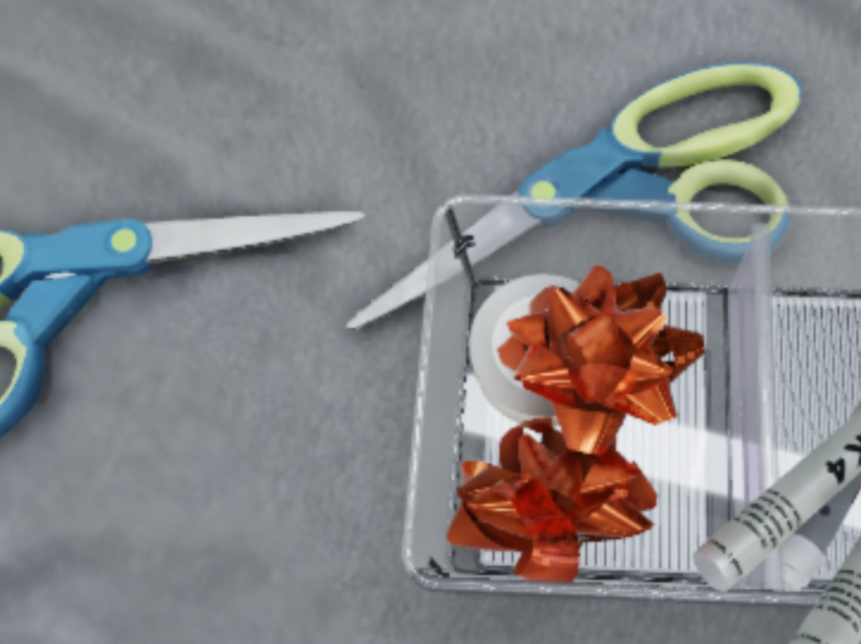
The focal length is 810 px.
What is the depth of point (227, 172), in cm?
33.3
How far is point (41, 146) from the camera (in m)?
0.342
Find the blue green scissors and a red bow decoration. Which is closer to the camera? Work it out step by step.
Blue green scissors: at (93, 255), depth ≈ 31.5 cm
Red bow decoration: at (517, 504), depth ≈ 25.0 cm
Compare the depths: 25.0 < 31.5
Answer: red bow decoration
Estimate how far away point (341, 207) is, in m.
0.329
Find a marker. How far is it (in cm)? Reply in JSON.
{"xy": [850, 445], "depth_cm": 24.7}
